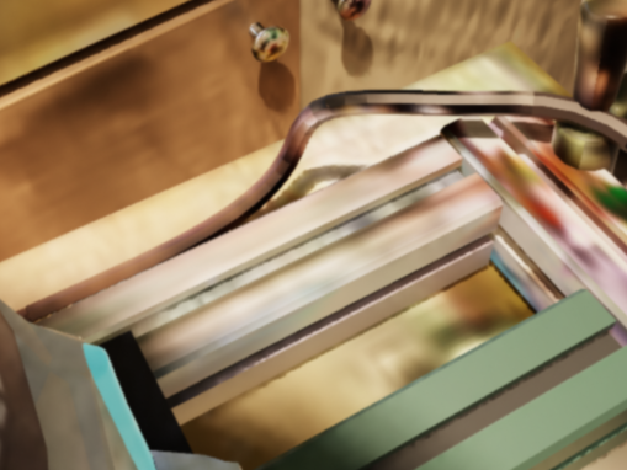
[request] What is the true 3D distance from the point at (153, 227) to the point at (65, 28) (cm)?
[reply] 23.4 cm
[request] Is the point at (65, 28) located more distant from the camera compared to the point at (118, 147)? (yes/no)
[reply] No
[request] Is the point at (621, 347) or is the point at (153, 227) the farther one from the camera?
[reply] The point at (153, 227)
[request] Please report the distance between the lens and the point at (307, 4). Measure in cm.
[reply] 66.7 cm
